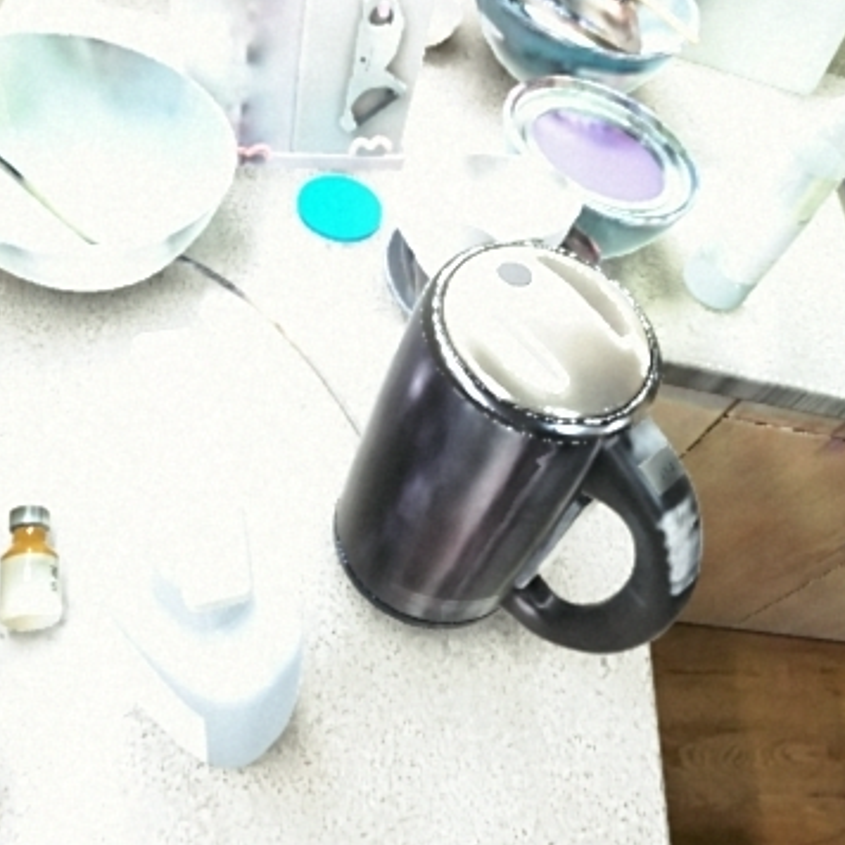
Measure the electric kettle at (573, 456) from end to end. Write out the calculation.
Actual span ≈ 17.0 cm
Endpoints: (375, 400), (695, 491)
Span in the image = √((695 - 375)² + (491 - 400)²) = 333 px
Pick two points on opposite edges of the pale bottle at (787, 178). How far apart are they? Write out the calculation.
Actual span ≈ 6.1 cm
Endpoints: (767, 161), (820, 206)
Span in the image = √((820 - 767)² + (206 - 161)²) = 70 px
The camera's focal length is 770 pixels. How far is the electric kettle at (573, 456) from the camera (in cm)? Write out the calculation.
Depth = focal length × actual span / span in the image = 770 × 17.0 / 333 = 39.3 cm
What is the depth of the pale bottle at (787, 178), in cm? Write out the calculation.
Depth = focal length × actual span / span in the image = 770 × 6.1 / 70 = 67.1 cm
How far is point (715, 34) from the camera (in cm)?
99.6
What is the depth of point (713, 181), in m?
0.900
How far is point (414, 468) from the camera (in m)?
0.396
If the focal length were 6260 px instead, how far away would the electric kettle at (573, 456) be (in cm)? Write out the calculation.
Depth = focal length × actual span / span in the image = 6260 × 17.0 / 333 = 319.6 cm
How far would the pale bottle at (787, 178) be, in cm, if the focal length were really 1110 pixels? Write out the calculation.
Depth = focal length × actual span / span in the image = 1110 × 6.1 / 70 = 96.7 cm
